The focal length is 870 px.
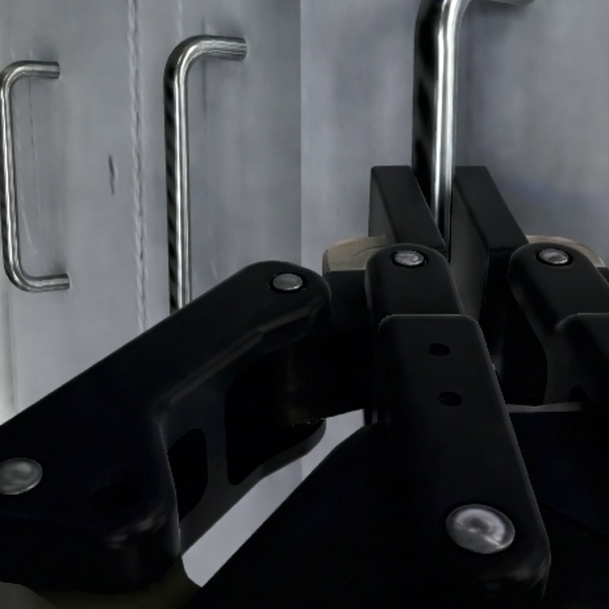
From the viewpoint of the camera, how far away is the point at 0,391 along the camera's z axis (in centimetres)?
48.9

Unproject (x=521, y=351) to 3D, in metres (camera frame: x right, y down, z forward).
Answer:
(0.032, 0.007, 0.131)

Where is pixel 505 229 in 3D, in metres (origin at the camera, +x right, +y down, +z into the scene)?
(0.033, -0.012, 0.142)

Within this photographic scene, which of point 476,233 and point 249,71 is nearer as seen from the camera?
point 476,233

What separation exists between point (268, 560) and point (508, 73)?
12.9 centimetres

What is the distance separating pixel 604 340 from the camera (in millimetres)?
100

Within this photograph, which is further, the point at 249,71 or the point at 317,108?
the point at 249,71

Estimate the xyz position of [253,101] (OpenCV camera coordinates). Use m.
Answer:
(-0.018, -0.070, 0.298)

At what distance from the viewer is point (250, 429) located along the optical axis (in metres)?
0.129

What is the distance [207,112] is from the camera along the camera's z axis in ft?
1.048

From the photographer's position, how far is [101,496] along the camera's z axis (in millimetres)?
88

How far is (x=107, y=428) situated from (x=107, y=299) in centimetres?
31.3

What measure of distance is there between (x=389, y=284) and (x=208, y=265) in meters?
0.218

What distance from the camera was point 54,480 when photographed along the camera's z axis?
0.086 m

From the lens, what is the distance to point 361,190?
0.700ft

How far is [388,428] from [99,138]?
1.052ft

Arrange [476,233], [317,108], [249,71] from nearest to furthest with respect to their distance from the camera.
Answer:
1. [476,233]
2. [317,108]
3. [249,71]

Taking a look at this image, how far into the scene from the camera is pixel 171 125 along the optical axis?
284mm

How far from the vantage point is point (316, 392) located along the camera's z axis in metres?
0.125

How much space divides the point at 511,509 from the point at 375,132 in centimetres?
14.3

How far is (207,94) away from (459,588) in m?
0.271

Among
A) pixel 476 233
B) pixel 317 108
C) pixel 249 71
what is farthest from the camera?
pixel 249 71
